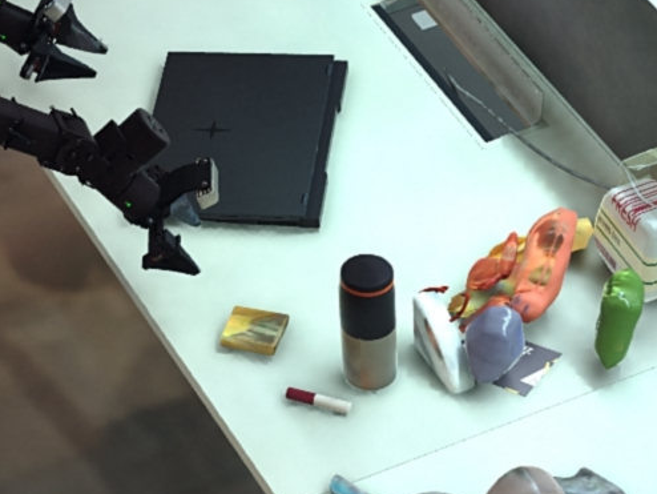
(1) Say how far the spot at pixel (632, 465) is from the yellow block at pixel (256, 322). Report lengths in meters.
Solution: 0.54
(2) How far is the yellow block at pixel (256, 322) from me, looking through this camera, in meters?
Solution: 4.39
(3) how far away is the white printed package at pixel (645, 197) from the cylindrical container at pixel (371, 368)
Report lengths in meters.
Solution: 0.42
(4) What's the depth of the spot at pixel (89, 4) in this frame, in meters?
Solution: 4.97
